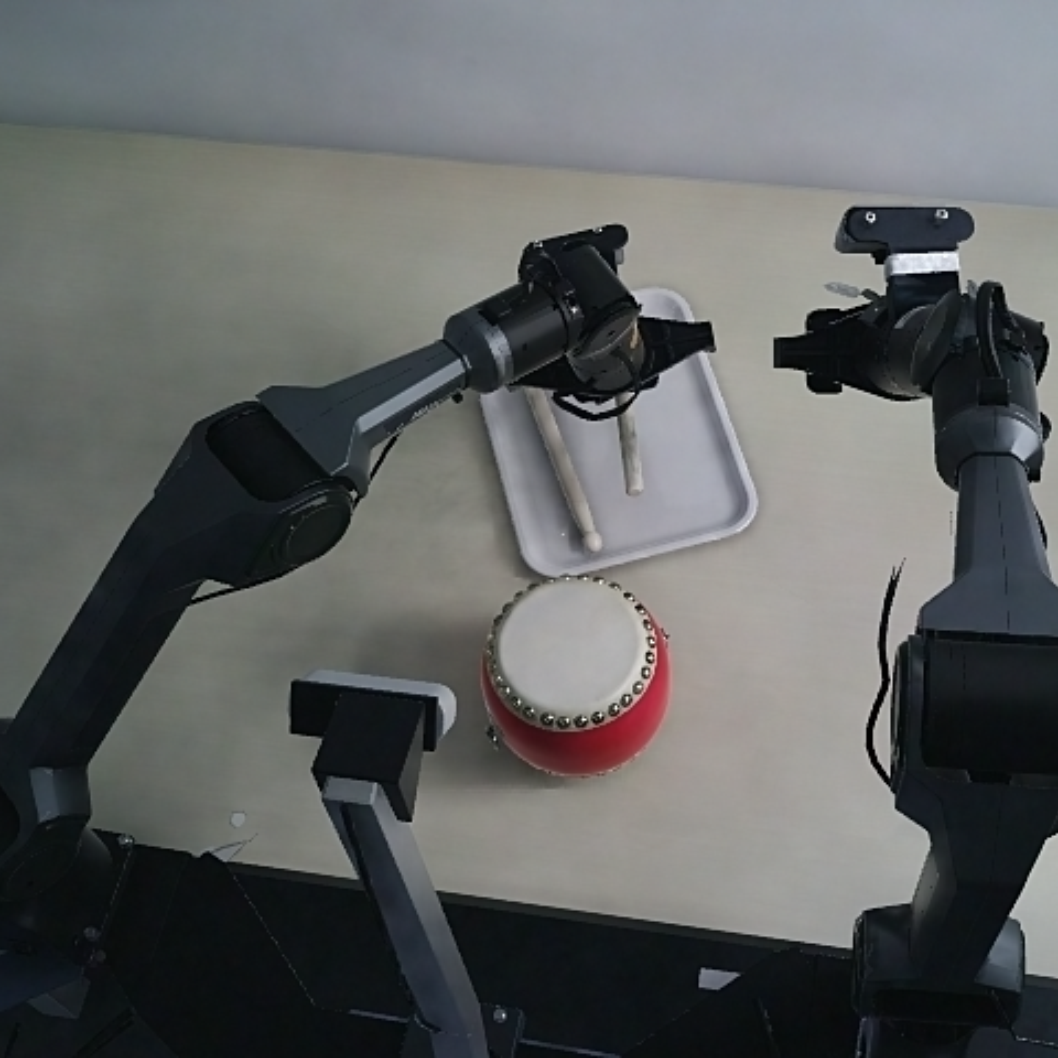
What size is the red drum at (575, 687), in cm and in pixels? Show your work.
Physical size ≈ 14.5 cm
Edge pixels: (575, 577), (575, 778)
Size in pixels = 778 - 577 = 201 px
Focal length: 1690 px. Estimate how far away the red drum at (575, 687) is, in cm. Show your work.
Depth = focal length * physical size / size in pixels = 1690 * 14.5 / 201 = 121.9 cm
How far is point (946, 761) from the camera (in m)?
0.776
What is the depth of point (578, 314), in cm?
112.8
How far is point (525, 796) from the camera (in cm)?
125.7
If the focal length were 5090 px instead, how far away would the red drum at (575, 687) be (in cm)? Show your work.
Depth = focal length * physical size / size in pixels = 5090 * 14.5 / 201 = 367.2 cm
